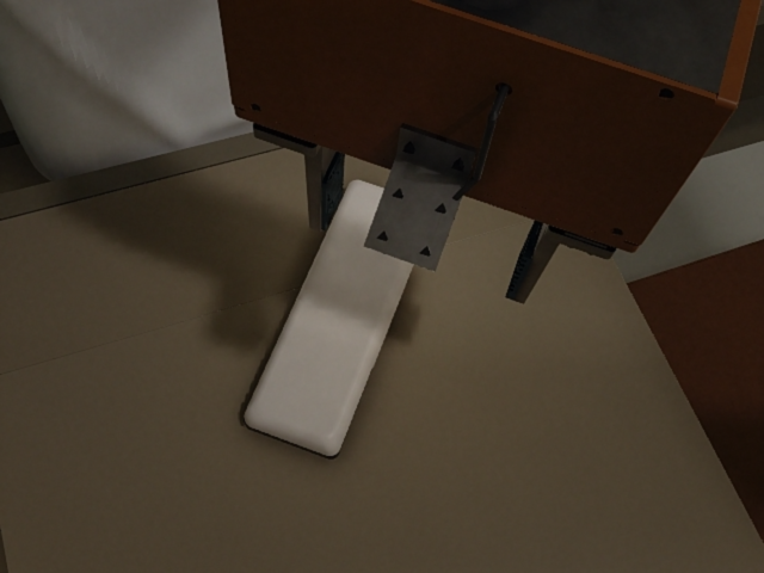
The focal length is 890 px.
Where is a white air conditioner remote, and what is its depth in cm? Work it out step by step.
Pixel: (301, 394)
Edge pixels: (296, 300), (385, 336)
Size in pixels = sqrt((385 - 296)^2 + (336 - 300)^2) = 96 px
True size: about 5.5 cm
Depth = focal length * true size / size in pixels = 890 * 5.5 / 96 = 51.0 cm
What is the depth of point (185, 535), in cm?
46.1
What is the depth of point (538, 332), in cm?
52.5
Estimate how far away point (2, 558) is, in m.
0.45
